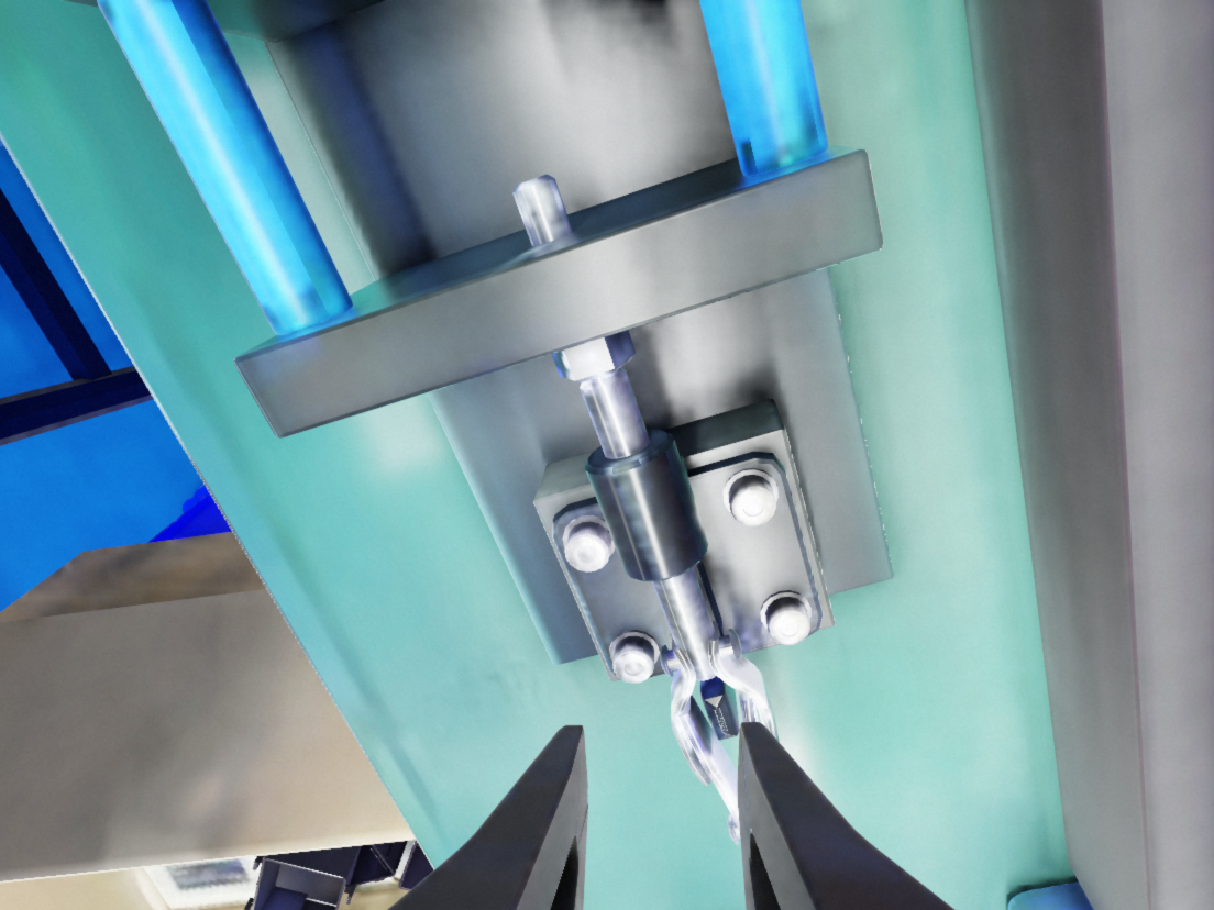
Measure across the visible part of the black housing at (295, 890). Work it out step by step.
True size: about 8.9 cm
Edge pixels: (256, 882), (350, 903)
Size in pixels = sqrt((350 - 256)^2 + (903 - 882)^2) = 96 px
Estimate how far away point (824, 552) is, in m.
0.223
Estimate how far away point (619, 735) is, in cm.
27.5
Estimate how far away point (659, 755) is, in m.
0.279
